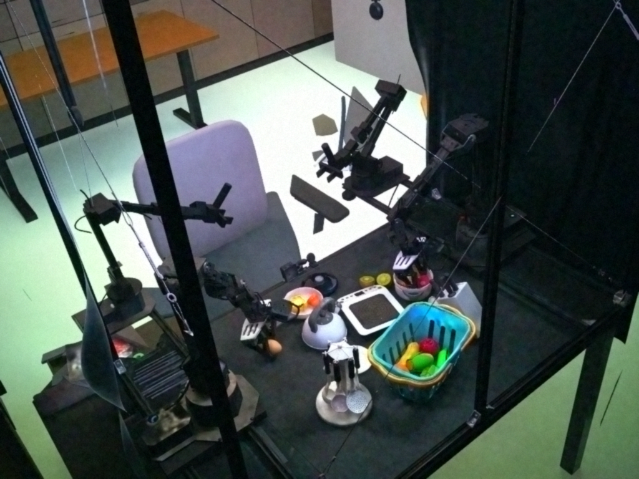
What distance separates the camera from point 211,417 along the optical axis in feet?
5.040

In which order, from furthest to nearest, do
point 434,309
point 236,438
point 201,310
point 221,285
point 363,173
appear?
point 363,173 → point 434,309 → point 221,285 → point 236,438 → point 201,310

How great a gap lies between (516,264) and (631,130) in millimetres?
558

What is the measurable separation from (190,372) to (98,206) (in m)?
0.525

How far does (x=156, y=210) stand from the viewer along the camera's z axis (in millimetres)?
1839

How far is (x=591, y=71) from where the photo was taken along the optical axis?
5.265 ft

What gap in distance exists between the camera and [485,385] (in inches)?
58.22

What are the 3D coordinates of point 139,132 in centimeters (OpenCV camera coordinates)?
(-19.2, -11.4, 69.8)

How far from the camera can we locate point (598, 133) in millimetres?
1662

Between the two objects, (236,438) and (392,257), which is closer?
(236,438)

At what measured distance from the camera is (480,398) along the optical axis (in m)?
1.492

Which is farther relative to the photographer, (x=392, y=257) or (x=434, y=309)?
(x=392, y=257)

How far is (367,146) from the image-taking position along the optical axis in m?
2.300

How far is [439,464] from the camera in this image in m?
1.489

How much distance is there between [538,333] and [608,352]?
30.6 centimetres

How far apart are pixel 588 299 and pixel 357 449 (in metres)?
0.815

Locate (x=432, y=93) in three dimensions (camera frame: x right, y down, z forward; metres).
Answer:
(0.359, -0.461, 2.072)
